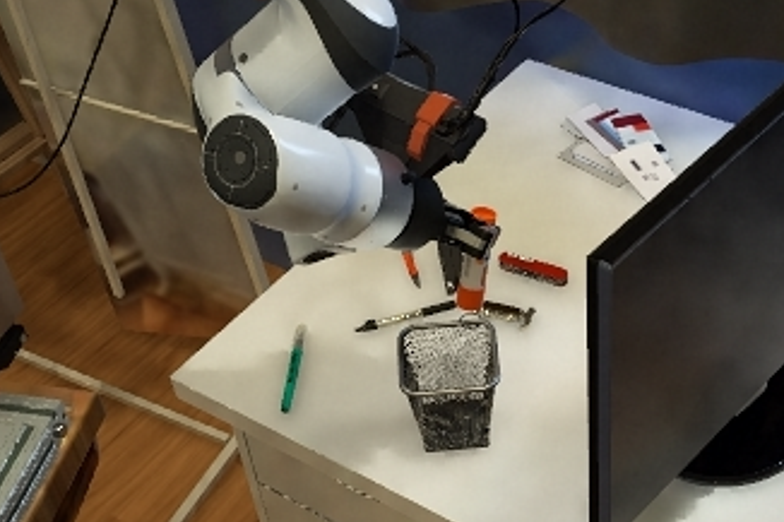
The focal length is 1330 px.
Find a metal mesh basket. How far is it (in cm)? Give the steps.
Position in the image: (467, 426)
Endpoints: (402, 390), (499, 381)
Apparent size = √((499 − 402)² + (390 − 381)²) = 97 px
Real size ≈ 9.7 cm
Depth = focal length × real size / apparent size = 1330 × 9.7 / 97 = 133.0 cm
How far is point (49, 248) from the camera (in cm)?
281.5
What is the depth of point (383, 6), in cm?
103.3
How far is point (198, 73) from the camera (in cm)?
107.1
